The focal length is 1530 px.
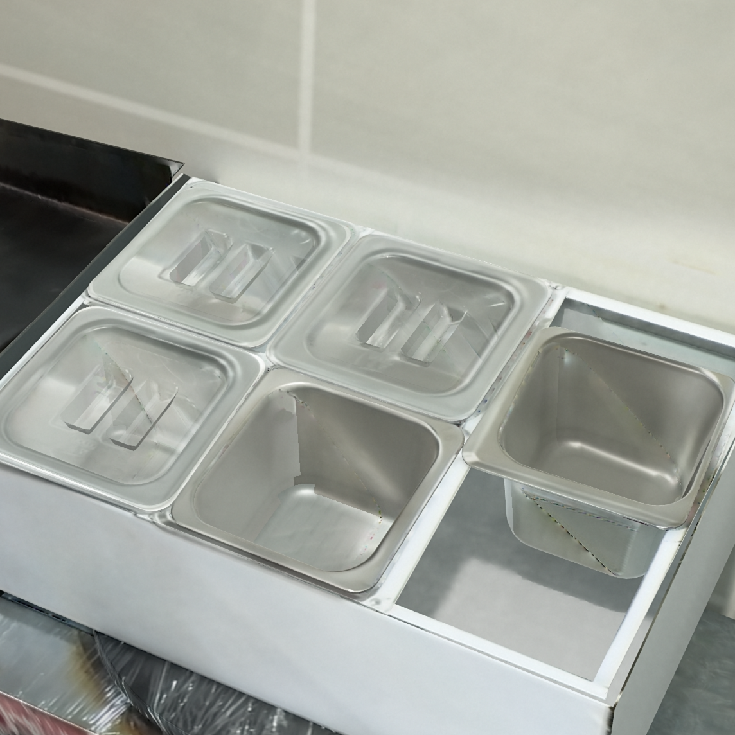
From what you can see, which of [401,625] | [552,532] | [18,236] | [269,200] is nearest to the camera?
[401,625]

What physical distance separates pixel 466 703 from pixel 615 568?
0.185 metres

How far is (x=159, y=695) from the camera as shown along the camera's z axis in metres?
1.083

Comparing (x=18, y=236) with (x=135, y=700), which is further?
(x=18, y=236)

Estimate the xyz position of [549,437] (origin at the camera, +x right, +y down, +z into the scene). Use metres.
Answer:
(0.146, 0.056, 1.222)

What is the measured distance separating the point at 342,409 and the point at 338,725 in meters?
0.229

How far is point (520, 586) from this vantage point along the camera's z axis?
119.2cm

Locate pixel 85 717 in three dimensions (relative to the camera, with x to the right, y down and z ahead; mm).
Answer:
(-199, 247, 1078)

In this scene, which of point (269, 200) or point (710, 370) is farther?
point (269, 200)

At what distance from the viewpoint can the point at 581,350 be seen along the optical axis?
1.179 meters

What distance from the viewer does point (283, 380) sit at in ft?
3.727

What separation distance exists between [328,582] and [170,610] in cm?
14.4

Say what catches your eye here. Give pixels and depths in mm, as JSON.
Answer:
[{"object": "open steel pan", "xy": [274, 502], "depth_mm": 1173}]

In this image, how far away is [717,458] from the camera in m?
1.083

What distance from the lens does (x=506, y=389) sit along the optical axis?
113.1cm

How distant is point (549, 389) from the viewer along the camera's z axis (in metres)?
1.194

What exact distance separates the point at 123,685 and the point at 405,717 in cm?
21.1

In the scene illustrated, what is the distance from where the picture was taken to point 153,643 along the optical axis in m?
1.107
